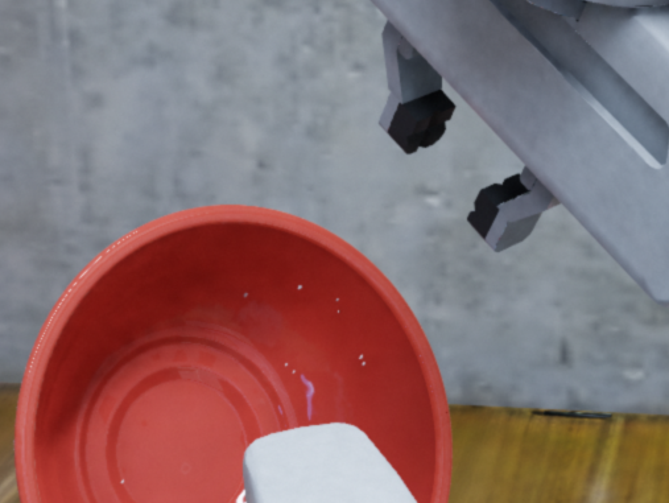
Does the camera see point (561,130) at a greater distance than point (135,215)?

No

What is the true 3D distance from point (263,62) to point (194,468) (cm)? Digits only.

57.5

Find out if point (33,328) is farther than 81 centimeters from the camera

Yes

